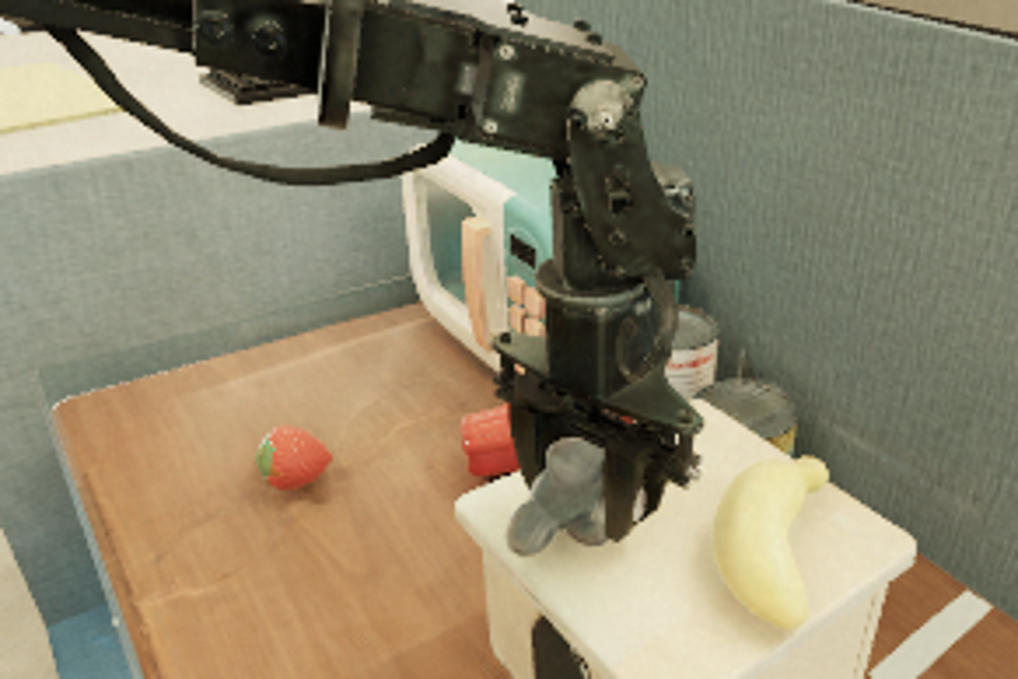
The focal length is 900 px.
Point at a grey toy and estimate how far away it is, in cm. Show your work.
Location: (578, 470)
Edges: (552, 444), (556, 538)
Size in the image = √((556 - 552)² + (538 - 444)²) = 94 px
Actual size ≈ 3.9 cm
Depth = focal length × actual size / size in the image = 900 × 3.9 / 94 = 37.3 cm
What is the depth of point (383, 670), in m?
0.453
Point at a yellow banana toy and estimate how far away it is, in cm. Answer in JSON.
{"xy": [750, 498], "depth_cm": 36.4}
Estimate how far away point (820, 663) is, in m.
0.397
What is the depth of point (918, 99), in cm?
44.4
